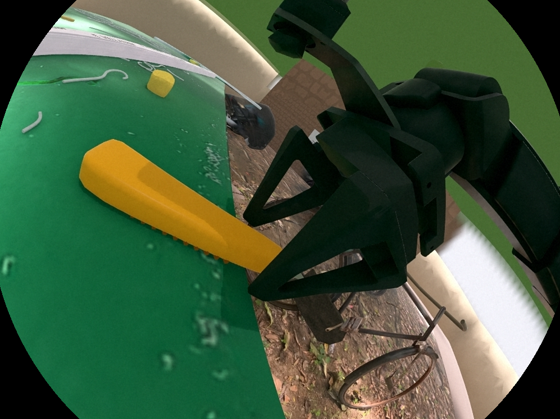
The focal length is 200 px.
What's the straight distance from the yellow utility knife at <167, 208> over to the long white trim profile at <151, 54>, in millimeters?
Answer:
489 millimetres
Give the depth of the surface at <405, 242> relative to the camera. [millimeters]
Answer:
64 millimetres
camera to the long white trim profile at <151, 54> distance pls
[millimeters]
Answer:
303 millimetres
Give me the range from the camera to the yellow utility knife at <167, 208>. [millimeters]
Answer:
84 millimetres
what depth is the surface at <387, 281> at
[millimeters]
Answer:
83 millimetres
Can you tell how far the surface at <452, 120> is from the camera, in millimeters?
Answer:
72 millimetres
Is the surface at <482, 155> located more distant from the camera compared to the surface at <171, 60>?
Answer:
no
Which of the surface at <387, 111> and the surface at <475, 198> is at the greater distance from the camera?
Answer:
the surface at <475, 198>
